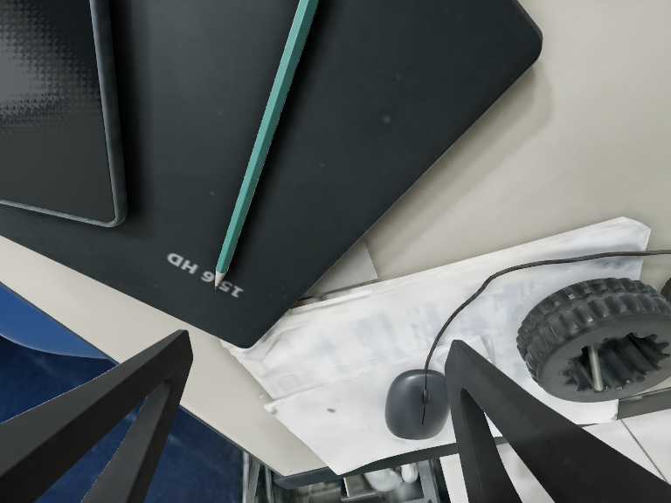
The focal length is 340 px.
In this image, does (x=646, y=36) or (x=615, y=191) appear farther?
(x=615, y=191)

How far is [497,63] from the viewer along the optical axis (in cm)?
14.5

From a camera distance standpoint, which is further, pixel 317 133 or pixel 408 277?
pixel 408 277

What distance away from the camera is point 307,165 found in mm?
173

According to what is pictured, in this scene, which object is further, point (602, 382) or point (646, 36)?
point (602, 382)

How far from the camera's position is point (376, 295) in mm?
244

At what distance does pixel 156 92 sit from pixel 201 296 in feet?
0.41

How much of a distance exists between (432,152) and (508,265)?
0.11m

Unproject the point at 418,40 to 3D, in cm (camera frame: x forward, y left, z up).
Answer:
(14.1, -3.5, 8.8)

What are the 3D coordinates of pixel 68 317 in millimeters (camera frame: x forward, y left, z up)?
(273, 215, -53)

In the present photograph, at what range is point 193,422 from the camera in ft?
3.58

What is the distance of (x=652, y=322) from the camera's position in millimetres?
202

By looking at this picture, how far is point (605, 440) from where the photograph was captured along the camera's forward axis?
71.1 centimetres

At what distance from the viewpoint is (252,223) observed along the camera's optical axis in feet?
0.64

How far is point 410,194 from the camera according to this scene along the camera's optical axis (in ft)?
0.67

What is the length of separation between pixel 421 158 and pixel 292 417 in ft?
0.92

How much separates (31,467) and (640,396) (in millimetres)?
435
